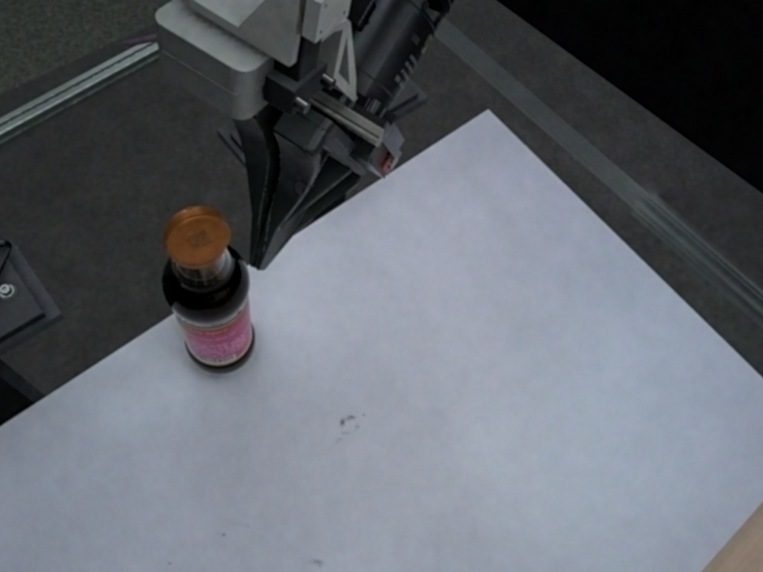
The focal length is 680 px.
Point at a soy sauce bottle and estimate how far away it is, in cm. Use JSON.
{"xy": [201, 239], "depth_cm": 41.7}
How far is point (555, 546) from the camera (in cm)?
60.9
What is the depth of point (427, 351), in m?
0.67
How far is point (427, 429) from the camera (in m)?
0.64
